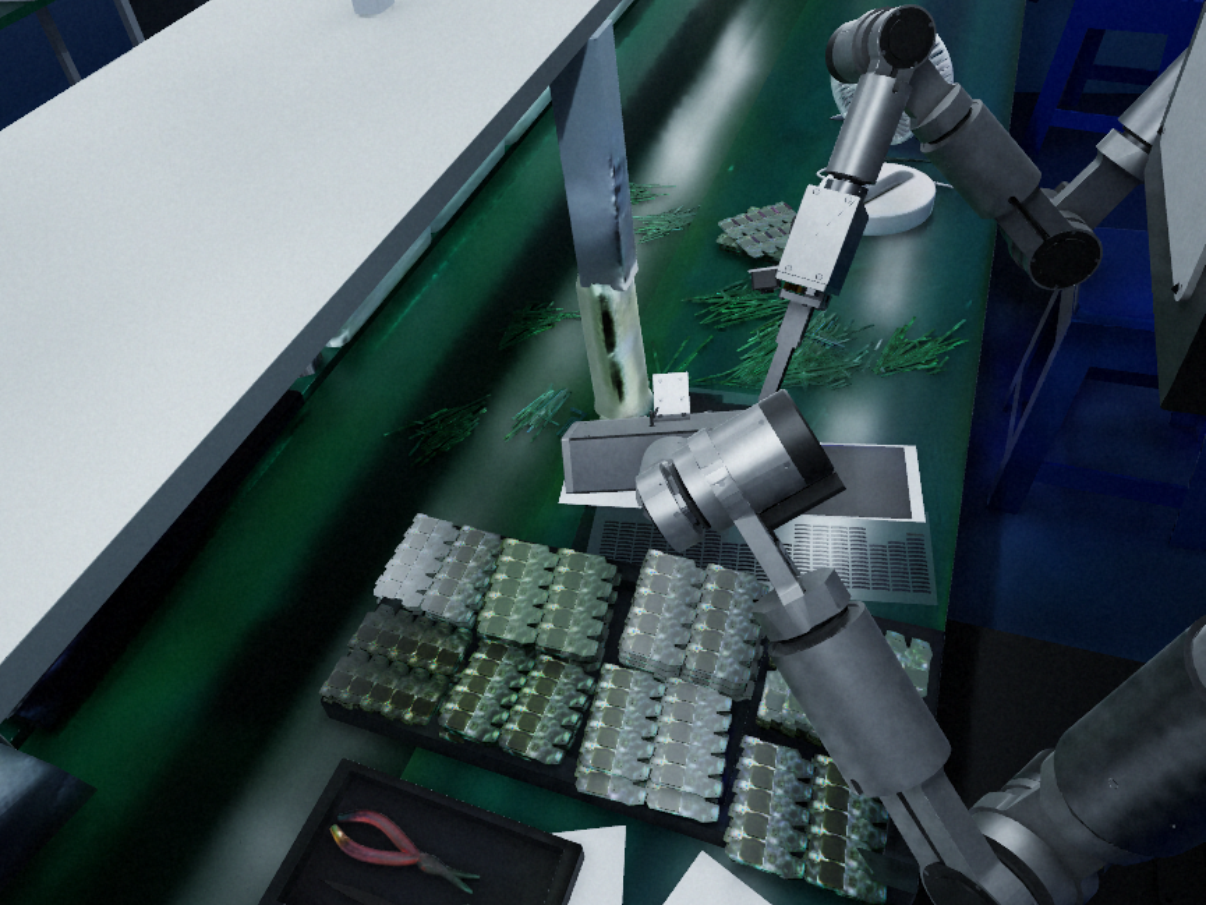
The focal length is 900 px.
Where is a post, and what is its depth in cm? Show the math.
Position in the image: (593, 177)
Edge pixels: (570, 224), (632, 217)
Size in pixels = √((632 - 570)² + (224 - 217)²) = 62 px
True size ≈ 6.4 cm
Distance from the camera = focal length × true size / size in pixels = 900 × 6.4 / 62 = 92.9 cm
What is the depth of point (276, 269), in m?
0.526
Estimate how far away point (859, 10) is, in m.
1.791
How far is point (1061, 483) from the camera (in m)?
1.690
